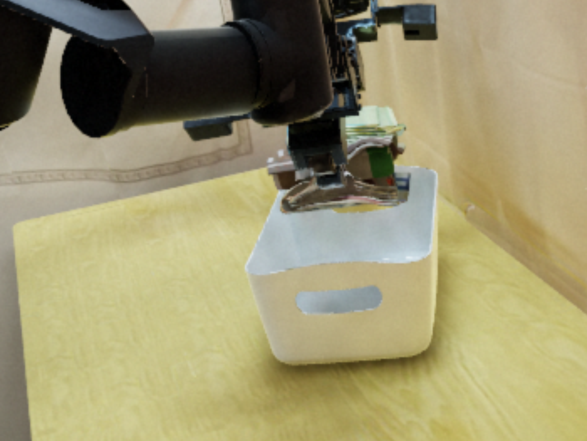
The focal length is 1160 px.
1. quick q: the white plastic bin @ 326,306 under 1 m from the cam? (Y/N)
N
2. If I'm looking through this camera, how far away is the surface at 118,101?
0.86 m
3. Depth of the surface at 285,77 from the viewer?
0.96 m
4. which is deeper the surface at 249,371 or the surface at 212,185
the surface at 212,185
